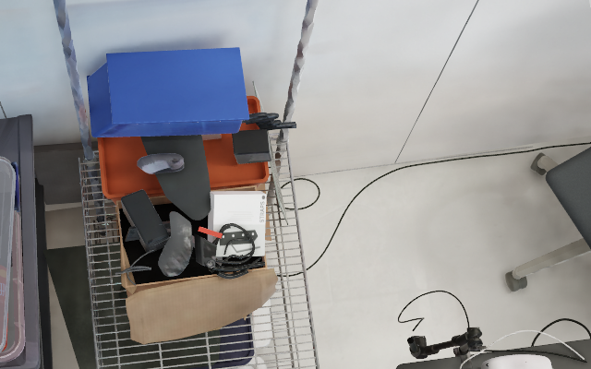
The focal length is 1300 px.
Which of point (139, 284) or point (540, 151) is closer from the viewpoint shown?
point (139, 284)

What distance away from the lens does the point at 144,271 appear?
3095mm

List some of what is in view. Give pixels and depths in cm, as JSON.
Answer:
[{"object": "white carton", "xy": [242, 212], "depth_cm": 303.4}, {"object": "blue plastic bin", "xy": [166, 89], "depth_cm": 287.7}, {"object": "dark grey box", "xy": [255, 142], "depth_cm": 307.0}, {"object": "office chair", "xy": [572, 187], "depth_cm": 367.6}, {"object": "cardboard box", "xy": [159, 301], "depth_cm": 305.5}]

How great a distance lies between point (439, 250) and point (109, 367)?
3.792ft

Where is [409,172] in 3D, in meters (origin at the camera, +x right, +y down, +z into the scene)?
(0.363, -0.037, 4.158)

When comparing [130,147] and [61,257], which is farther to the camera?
[61,257]

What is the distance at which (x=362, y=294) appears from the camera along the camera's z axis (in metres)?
4.026

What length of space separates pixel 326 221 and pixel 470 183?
48.4 cm

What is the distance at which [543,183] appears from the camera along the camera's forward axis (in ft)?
13.737

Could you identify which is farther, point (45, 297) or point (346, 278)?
point (346, 278)

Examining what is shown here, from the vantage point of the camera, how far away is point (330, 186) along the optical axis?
13.520ft

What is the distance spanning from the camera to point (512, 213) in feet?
13.607

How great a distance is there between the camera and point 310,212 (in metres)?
4.090

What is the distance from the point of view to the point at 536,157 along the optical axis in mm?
4149

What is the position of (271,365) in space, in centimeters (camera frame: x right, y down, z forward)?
(-7.1, 54.7, 393.6)

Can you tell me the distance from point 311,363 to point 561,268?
0.852 meters

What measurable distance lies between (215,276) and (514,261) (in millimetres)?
1365

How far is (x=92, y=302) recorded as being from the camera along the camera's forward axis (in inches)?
126.45
